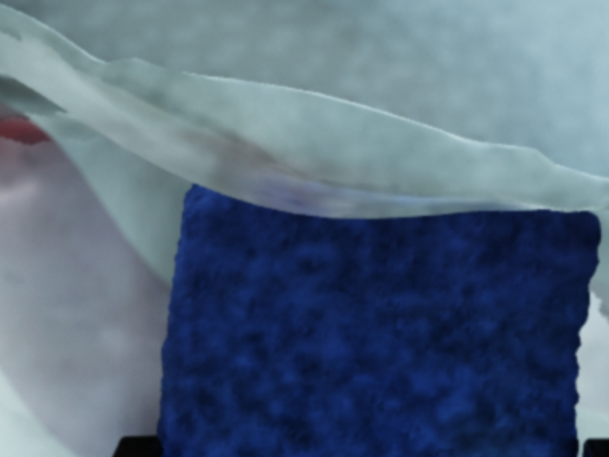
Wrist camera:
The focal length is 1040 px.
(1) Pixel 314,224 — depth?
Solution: 14 centimetres.
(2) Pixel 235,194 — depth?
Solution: 10 centimetres.
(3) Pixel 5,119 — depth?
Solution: 15 centimetres.
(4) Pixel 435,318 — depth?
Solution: 15 centimetres.
